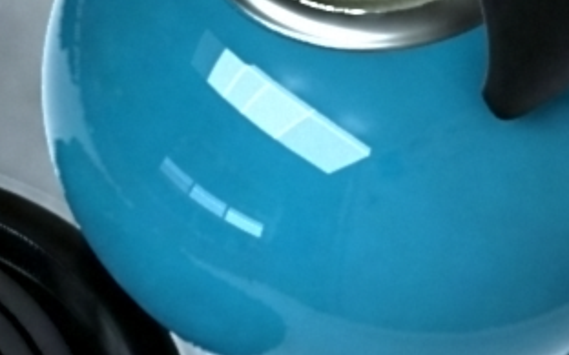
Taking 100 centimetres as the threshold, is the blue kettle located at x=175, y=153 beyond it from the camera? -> no
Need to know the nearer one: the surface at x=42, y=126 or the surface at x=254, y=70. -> the surface at x=254, y=70
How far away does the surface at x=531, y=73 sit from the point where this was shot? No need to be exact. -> ~55 centimetres
